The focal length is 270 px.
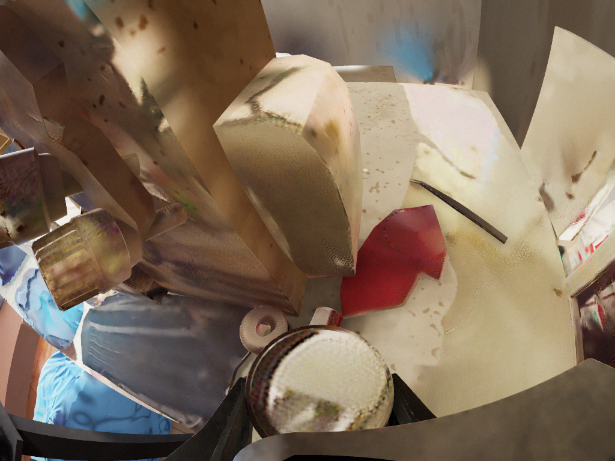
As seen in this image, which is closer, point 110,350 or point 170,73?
point 170,73

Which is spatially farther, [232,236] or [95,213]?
[232,236]

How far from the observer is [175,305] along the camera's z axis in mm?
226

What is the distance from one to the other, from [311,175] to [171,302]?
20.1 centimetres

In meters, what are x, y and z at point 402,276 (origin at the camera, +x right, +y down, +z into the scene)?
(0.079, 0.038, 0.212)

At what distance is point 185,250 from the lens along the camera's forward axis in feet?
0.489

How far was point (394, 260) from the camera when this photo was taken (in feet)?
0.728

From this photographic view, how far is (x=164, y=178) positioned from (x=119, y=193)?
0.029m

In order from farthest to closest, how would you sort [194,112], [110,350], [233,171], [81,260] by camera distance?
[110,350] > [233,171] > [194,112] > [81,260]

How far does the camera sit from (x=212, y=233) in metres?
0.126

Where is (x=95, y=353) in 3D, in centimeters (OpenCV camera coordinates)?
(-22.7, 13.2, 20.1)

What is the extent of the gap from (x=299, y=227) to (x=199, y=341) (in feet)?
0.471

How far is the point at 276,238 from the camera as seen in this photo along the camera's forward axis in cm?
15.5

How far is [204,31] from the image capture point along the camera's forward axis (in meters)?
0.079

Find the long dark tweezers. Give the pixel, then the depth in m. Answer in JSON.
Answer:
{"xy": [466, 210], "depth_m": 0.237}

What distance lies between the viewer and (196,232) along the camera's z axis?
12.8 centimetres

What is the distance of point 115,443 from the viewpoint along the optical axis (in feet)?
1.172

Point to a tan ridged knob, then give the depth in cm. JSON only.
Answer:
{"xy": [84, 265], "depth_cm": 6.2}

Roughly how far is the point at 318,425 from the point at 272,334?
0.109 meters
